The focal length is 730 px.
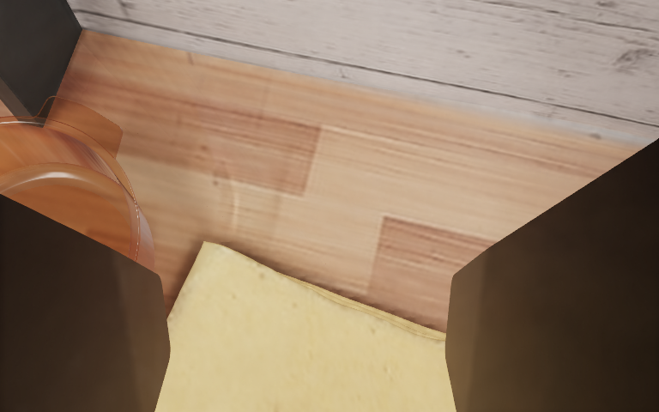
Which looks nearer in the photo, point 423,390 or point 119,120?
point 423,390

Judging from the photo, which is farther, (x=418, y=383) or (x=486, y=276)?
(x=418, y=383)

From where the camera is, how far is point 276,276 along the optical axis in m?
0.253

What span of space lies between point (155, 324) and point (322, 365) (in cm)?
16.8

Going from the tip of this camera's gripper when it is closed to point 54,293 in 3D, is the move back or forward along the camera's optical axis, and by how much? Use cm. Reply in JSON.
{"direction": "back", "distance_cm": 3.3}

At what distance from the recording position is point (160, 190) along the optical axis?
10.80 inches

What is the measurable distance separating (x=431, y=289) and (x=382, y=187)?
0.043m

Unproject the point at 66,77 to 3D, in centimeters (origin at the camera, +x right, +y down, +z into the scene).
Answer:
(-10.5, -5.1, 29.0)

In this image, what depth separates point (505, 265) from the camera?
59 millimetres

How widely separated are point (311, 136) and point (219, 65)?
48mm

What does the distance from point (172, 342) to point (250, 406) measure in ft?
0.112

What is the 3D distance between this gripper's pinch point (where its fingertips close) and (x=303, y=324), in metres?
0.165

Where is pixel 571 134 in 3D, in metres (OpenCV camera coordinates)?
(0.094, -0.028, 0.282)

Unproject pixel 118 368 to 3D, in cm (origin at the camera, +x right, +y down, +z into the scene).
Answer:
(-1.9, 1.5, 6.7)

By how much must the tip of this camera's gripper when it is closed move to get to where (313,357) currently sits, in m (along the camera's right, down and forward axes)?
(-0.003, 0.038, 0.158)

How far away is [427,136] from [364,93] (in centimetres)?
3.0

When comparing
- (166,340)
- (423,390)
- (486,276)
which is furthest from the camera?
(423,390)

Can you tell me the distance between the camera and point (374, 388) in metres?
0.240

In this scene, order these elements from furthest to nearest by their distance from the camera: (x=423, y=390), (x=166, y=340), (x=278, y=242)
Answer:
(x=278, y=242)
(x=423, y=390)
(x=166, y=340)

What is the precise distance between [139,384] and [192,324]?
0.179 m

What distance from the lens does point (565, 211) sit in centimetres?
4.6

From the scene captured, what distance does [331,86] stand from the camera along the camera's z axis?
289 millimetres

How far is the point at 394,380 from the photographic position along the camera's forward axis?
0.242 metres

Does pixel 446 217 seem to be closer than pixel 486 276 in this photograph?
No

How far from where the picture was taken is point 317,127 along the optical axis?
0.928 feet

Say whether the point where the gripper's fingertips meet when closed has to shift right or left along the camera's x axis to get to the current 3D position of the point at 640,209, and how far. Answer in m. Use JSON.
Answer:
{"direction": "right", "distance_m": 0.018}

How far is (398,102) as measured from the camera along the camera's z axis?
0.939ft
